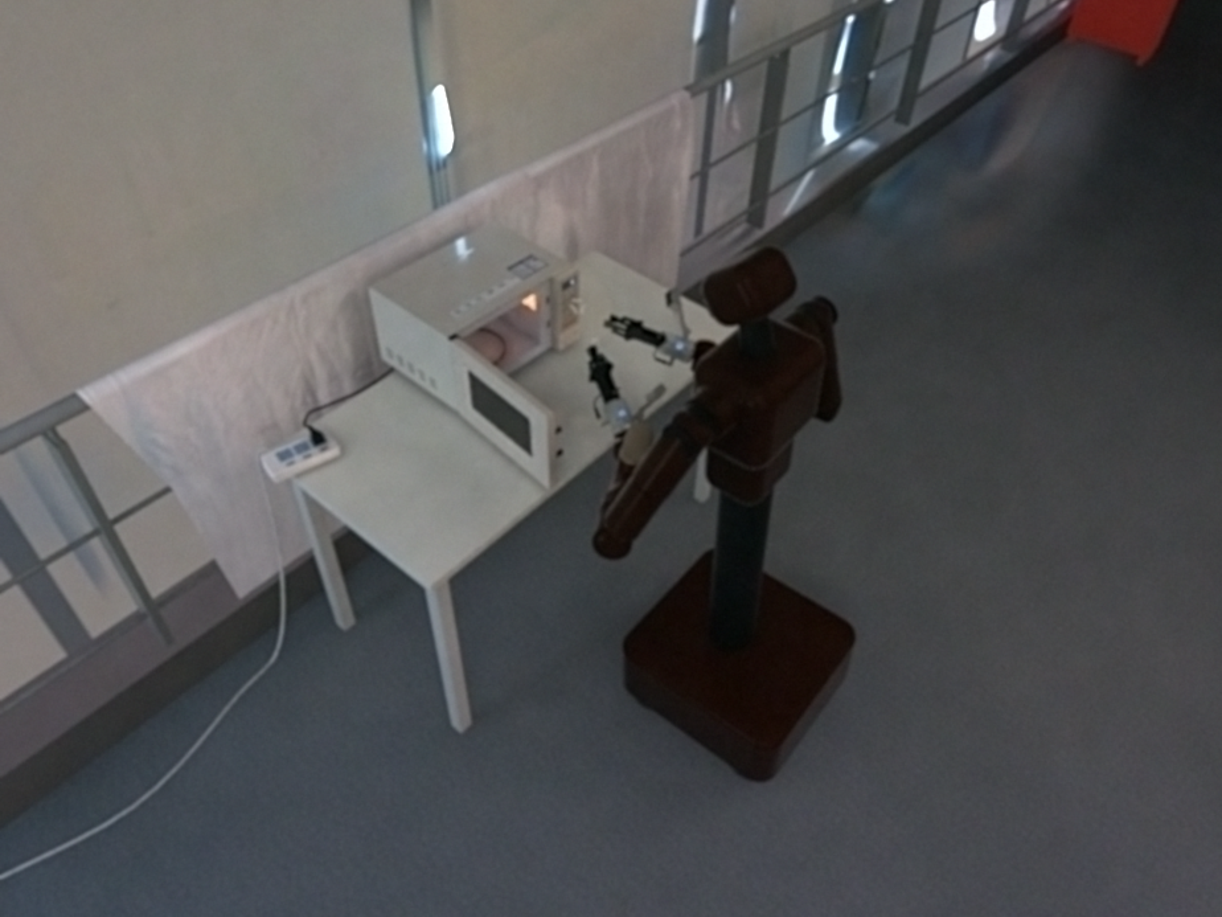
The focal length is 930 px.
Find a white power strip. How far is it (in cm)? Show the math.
Location: (292, 458)
Opposite edges: (266, 470), (336, 440)
Span in the image = √((336 - 266)² + (470 - 440)²) = 76 px
Physical span ≈ 17.4 cm
Depth = focal length · physical span / span in the image = 930 · 17.4 / 76 = 212.9 cm
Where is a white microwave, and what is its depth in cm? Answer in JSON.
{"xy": [487, 282], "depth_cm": 242.2}
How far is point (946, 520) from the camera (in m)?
3.28
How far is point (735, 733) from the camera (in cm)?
237.5
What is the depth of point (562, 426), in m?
2.42
